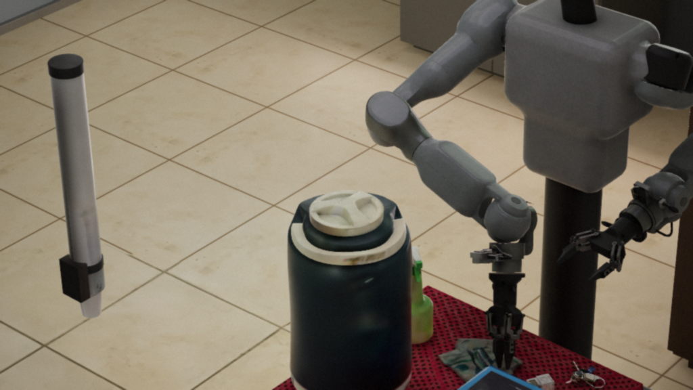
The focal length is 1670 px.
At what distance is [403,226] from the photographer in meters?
3.259

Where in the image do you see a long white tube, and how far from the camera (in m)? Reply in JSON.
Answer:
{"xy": [75, 137], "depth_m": 3.407}

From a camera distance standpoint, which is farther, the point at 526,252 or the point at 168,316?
the point at 168,316

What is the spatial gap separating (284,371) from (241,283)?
48.3cm

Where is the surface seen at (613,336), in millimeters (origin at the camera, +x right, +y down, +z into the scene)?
(785, 417, 4913)

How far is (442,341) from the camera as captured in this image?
3.641 metres

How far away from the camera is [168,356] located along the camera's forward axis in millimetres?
4874

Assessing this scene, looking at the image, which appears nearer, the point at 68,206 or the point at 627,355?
the point at 68,206

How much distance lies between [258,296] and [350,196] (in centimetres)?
190.5

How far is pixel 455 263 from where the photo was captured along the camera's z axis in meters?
5.271

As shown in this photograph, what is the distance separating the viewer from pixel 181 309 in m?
5.082

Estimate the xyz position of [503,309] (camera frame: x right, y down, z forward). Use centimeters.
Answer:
(32.6, 23.7, 347.7)

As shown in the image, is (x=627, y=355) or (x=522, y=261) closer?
(x=627, y=355)

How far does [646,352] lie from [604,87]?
61.07 inches

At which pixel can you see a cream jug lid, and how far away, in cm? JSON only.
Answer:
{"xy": [348, 218], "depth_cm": 322.4}

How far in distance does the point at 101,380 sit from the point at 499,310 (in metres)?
1.675

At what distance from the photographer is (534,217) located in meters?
3.488

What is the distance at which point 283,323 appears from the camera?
5.004 metres

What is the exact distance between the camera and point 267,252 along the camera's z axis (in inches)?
210.56
